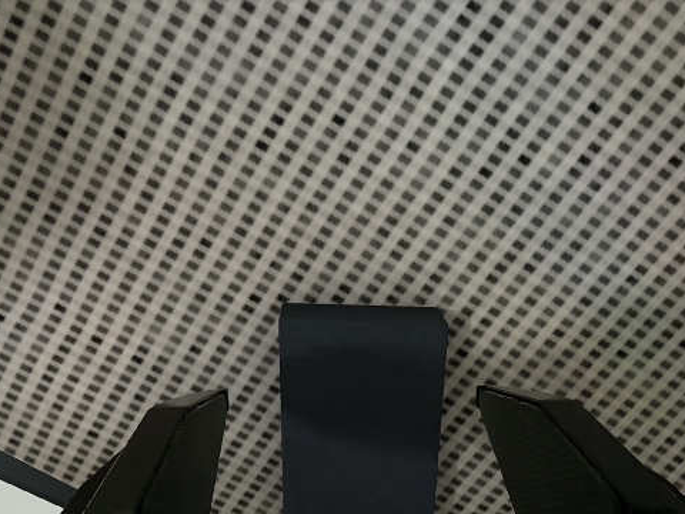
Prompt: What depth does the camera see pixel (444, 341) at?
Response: 12.4 centimeters

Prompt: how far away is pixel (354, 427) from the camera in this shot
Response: 13.0 centimeters

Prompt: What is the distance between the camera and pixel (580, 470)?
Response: 7.1 centimeters

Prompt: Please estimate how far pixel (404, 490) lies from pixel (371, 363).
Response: 4.3 centimeters

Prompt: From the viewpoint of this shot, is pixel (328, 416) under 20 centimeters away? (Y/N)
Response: Y

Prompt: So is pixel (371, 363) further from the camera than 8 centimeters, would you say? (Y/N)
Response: Y

